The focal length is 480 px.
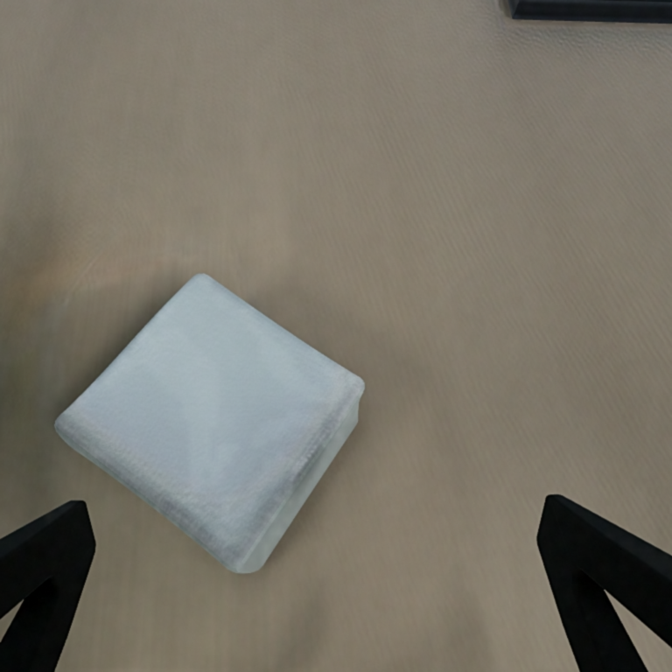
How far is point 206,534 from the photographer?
0.590ft

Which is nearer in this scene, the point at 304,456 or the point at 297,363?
the point at 304,456

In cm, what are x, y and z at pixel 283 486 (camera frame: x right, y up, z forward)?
(-2.0, -5.7, 18.3)

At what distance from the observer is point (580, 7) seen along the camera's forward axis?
38.6cm

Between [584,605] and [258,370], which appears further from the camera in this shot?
[258,370]

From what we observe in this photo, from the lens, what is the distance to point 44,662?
0.087 metres

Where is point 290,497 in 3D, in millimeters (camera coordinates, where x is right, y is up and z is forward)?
(-18, -62, 184)

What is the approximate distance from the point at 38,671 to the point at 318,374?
0.138m

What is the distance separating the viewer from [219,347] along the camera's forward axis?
21.4cm

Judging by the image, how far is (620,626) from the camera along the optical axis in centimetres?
8.9

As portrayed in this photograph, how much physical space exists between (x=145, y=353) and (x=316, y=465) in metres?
0.090

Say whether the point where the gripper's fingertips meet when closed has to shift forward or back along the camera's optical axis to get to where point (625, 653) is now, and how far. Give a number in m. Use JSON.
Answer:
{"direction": "back", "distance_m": 0.020}

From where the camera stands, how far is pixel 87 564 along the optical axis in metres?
0.102

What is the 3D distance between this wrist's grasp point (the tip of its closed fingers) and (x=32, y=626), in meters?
0.056

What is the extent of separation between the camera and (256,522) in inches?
7.01

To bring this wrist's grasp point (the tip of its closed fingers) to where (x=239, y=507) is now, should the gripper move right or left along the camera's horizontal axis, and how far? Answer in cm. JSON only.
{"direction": "left", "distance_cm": 3.3}

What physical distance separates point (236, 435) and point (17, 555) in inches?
4.70

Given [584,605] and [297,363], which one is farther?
[297,363]

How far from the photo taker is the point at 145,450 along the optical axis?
195mm

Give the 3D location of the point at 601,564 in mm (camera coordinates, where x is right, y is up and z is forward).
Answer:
(47, -40, 84)

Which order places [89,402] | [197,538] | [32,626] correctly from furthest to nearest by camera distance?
[89,402], [197,538], [32,626]

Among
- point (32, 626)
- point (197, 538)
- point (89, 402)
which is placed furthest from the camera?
point (89, 402)

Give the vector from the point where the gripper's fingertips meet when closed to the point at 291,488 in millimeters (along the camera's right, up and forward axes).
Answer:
(-13, -18, 78)

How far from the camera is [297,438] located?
193 millimetres

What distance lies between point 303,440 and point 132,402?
0.075 meters

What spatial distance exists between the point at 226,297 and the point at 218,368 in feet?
0.113

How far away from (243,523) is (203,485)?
0.075 ft
